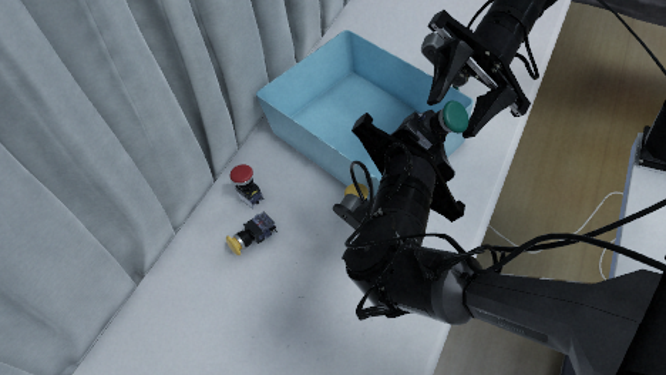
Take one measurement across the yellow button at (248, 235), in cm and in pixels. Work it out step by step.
Physical size ~ 8.0 cm
Opposite edges: (230, 249), (272, 219)
Apparent size = sqrt((272 - 230)**2 + (249 - 219)**2) = 52 px
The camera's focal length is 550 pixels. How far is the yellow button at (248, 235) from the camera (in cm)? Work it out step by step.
Distance from the camera = focal length * physical size / apparent size = 550 * 8.0 / 52 = 84.6 cm
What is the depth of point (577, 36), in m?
2.31
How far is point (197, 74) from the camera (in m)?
0.79
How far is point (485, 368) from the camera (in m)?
1.51
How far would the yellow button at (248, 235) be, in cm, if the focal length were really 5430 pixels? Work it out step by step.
Distance from the camera = focal length * physical size / apparent size = 5430 * 8.0 / 52 = 835.4 cm
